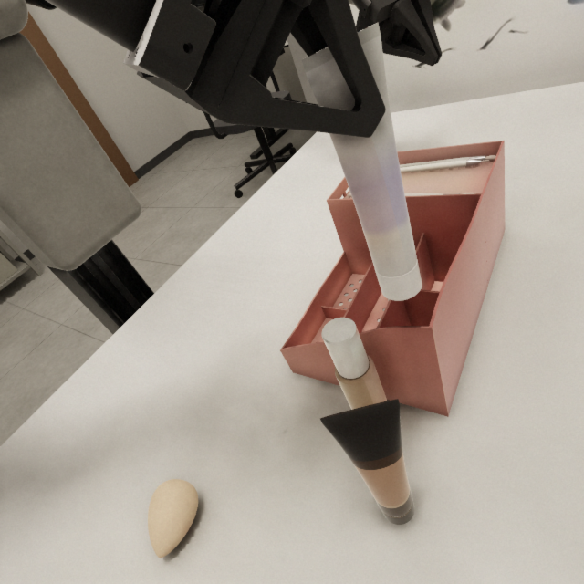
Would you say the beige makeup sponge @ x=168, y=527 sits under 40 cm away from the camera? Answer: yes
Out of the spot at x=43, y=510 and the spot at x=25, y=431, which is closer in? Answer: the spot at x=43, y=510
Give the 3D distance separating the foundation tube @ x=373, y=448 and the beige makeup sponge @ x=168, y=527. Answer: ~19.7 cm
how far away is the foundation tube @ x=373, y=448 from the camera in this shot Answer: ~21.2 cm
